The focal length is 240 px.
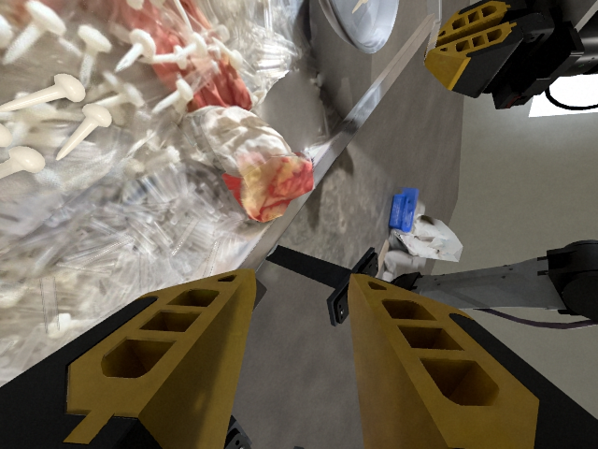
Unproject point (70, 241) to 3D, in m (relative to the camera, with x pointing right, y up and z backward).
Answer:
(-0.166, -0.013, -0.173)

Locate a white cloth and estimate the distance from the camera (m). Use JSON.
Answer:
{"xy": [248, 147], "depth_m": 0.258}

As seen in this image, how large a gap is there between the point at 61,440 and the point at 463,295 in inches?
18.97

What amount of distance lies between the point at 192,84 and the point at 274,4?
151 millimetres

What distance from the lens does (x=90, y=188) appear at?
17.7cm

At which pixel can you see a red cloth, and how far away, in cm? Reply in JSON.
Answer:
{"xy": [218, 81], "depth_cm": 23.5}

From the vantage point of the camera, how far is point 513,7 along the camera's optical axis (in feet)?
0.685

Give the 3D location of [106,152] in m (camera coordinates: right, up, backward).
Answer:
(-0.143, 0.054, -0.176)

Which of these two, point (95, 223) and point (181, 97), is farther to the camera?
point (181, 97)

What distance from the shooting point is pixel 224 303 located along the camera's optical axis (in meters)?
0.066

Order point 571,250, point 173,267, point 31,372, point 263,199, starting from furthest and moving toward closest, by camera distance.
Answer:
point 571,250 → point 263,199 → point 173,267 → point 31,372

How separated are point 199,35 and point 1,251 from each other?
0.713ft

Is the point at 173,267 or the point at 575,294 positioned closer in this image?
the point at 173,267

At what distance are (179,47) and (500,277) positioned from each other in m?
0.487

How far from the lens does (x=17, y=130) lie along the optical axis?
0.144 metres

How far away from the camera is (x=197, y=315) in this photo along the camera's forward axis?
6.1cm

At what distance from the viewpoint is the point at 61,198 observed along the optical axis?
162mm

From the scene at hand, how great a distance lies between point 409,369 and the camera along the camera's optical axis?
44mm

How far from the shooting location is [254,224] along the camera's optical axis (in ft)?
0.987
